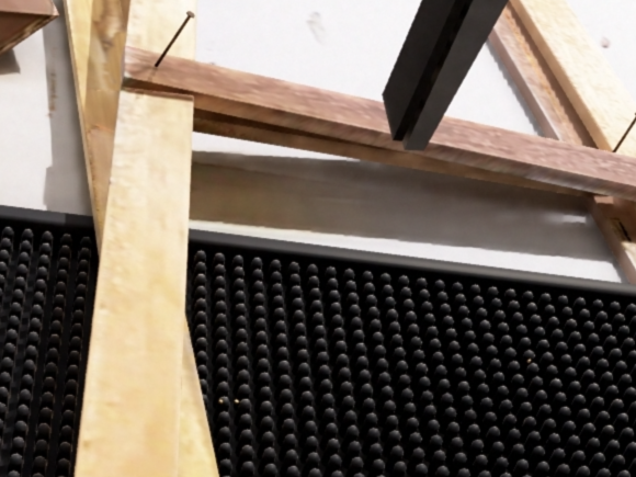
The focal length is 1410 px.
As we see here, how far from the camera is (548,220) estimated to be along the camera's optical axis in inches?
18.86

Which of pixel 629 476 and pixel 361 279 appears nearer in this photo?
pixel 629 476

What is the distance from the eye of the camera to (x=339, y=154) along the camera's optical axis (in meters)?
0.46

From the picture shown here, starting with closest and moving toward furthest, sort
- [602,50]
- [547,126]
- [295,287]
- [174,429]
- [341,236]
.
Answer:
[174,429] < [295,287] < [341,236] < [547,126] < [602,50]

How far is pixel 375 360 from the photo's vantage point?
0.39 m

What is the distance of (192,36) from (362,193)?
76mm

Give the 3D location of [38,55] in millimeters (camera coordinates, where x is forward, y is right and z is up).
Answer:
(496, -99, 65)

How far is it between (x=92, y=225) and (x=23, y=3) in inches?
4.52

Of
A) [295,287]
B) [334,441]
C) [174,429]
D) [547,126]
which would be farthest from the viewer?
[547,126]

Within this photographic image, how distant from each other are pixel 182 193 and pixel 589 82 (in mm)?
208

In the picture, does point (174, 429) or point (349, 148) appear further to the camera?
point (349, 148)

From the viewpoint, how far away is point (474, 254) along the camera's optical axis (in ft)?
1.49

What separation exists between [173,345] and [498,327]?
0.11 meters

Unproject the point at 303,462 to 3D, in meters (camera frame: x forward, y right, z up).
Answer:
(0.355, -0.004, -0.056)

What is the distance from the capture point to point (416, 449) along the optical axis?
0.36 metres

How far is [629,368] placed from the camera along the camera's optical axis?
413 mm

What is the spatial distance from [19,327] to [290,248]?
0.288ft

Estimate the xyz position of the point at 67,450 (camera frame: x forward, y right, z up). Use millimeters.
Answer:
(331, -59, -50)

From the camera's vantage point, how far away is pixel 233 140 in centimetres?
47.7

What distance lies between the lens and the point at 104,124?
1.444 feet

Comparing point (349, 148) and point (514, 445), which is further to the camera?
point (349, 148)

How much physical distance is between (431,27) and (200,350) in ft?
0.48

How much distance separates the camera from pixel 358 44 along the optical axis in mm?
555
